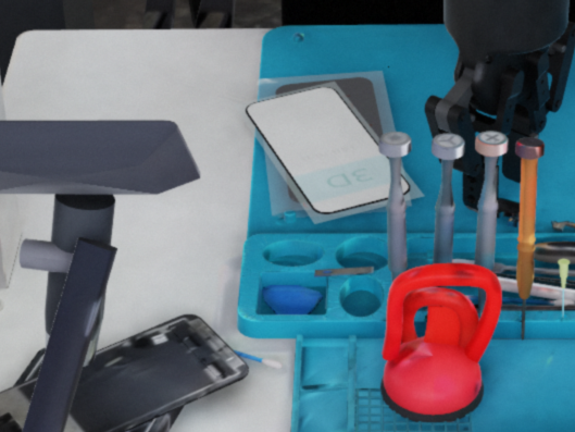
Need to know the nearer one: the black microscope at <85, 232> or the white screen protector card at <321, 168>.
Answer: the black microscope
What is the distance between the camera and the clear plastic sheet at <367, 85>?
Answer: 133.3 cm
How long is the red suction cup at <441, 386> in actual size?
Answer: 9.1 cm
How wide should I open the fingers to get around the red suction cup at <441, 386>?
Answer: 5.8 cm
